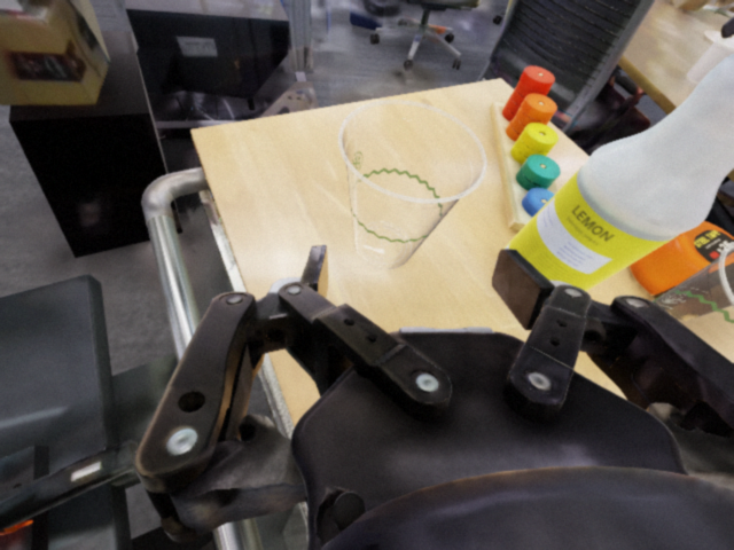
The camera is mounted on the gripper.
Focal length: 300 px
Straight-line distance, gripper fingertips to the orange disc at (539,111)?
[A] 49.3 cm [B] 82.4 cm [C] 137.8 cm [D] 29.5 cm
D

Is moving up or moving down in the wrist cam view what aims the gripper at the yellow disc at (533,132)?
[A] down [B] up
B

what correction lines the end effector up with the spot at pixel (257,276)? horizontal and vertical
[A] right: 11.0 cm, up: 5.3 cm [B] left: 11.0 cm, up: 5.3 cm [C] left: 11.0 cm, down: 5.3 cm [D] right: 11.0 cm, down: 5.3 cm
C

Between the wooden stacking toy at (515,191) and the red disc at (538,84), which lies closer to the gripper fingers?
[A] the red disc [B] the wooden stacking toy
B

Report fingertip-to-green disc at (540,175) range.
[A] 23.4 cm [B] 14.1 cm
A

